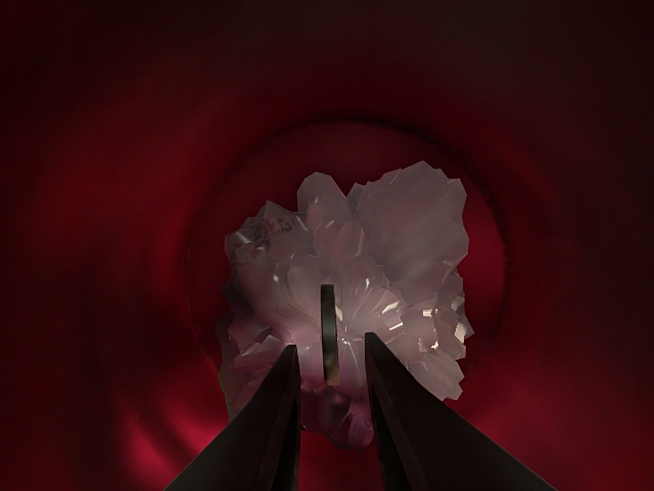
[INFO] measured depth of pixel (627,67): 6.6 centimeters.
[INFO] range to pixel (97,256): 11.8 centimeters.
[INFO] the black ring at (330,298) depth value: 12.1 centimeters.
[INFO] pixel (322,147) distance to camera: 17.5 centimeters.
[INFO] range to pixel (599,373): 12.4 centimeters.
